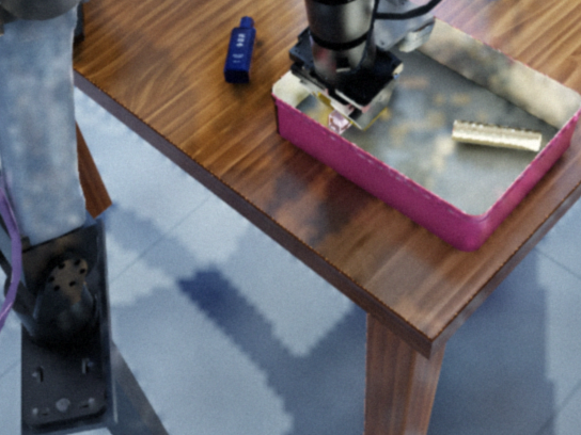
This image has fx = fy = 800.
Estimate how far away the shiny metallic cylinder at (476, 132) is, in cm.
76.3
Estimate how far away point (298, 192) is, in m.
0.792
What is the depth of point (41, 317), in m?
0.638
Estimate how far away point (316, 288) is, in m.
1.580
